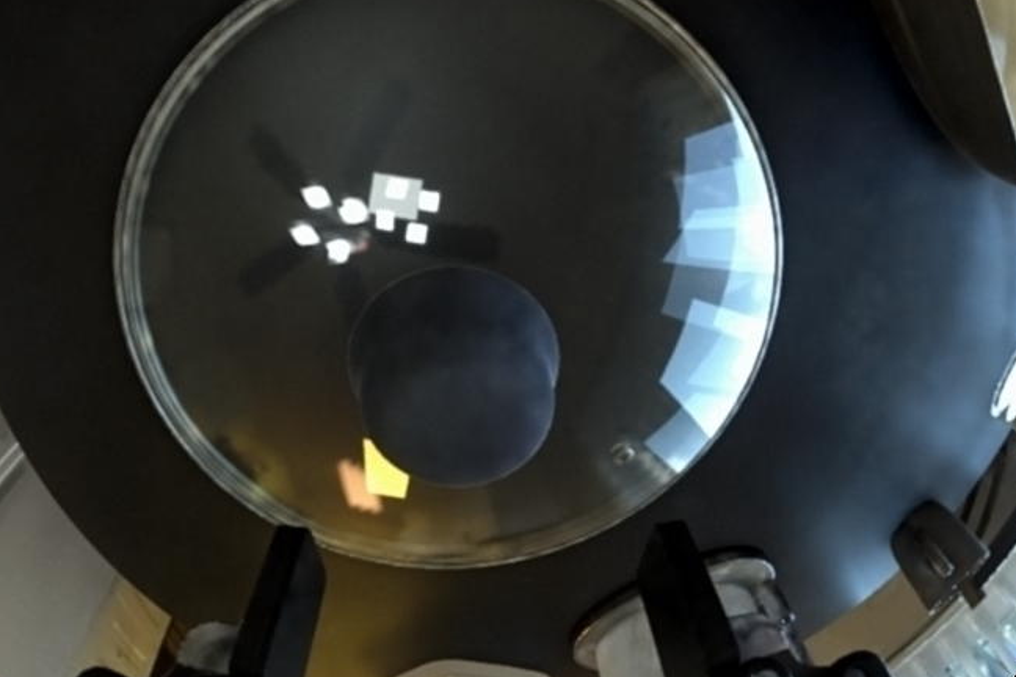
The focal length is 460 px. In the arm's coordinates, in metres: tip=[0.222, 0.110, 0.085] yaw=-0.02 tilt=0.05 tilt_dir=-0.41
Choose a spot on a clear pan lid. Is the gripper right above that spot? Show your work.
Clear pan lid: at (460, 293)
Spot straight below the gripper: (475, 468)
Gap right in the image: about -0.004 m
Gap up in the image: about 0.042 m
Image right, in the arm's axes = (cos(yaw), sin(yaw)) = (cos(-0.02), sin(-0.02)) = (1.000, -0.020)
Image up, in the arm's axes = (-sin(yaw), cos(yaw)) = (0.020, 1.000)
Move = gap right * image right + gap up * image up = -0.004 * (1.000, -0.020) + 0.042 * (0.020, 1.000) = (-0.003, 0.042) m
Target = tip + move = (0.222, 0.110) + (-0.003, 0.042) = (0.219, 0.152) m
Distance to move = sqrt((-0.003)^2 + 0.042^2) = 0.042 m
Lined up (within 0.02 m)? 0.042 >= 0.02, so no
